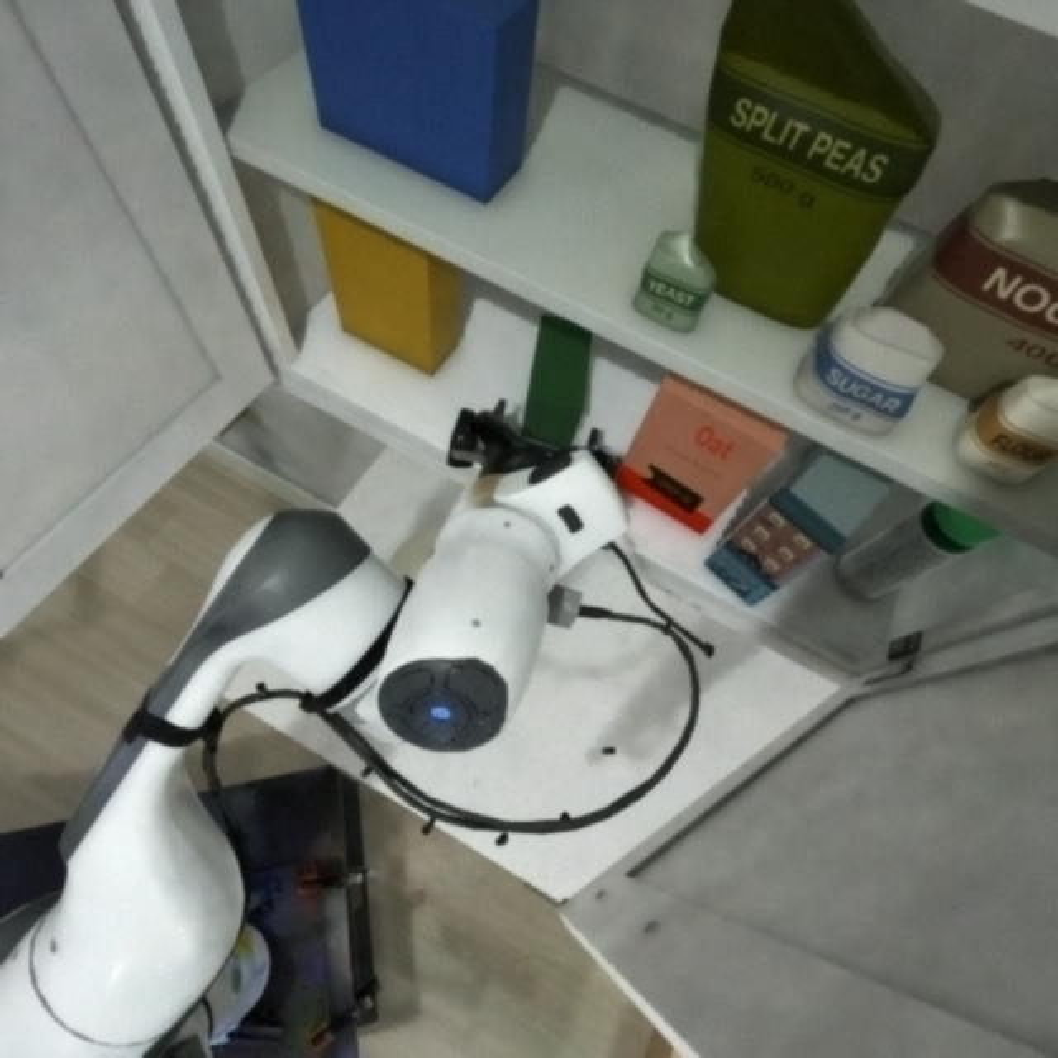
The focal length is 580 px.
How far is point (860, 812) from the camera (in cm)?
32.5
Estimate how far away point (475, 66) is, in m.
0.387
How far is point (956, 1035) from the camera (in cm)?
15.3
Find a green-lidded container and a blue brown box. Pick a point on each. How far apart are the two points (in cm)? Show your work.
Green-lidded container: pixel (915, 548), depth ≈ 54.9 cm
Blue brown box: pixel (748, 561), depth ≈ 57.6 cm
Gap across the image ≈ 14.7 cm
Depth gap = 57.6 - 54.9 = 2.7 cm
Straight-line distance = √(gap across the image² + depth gap²) = √(14.7² + 2.7²) = 14.9 cm
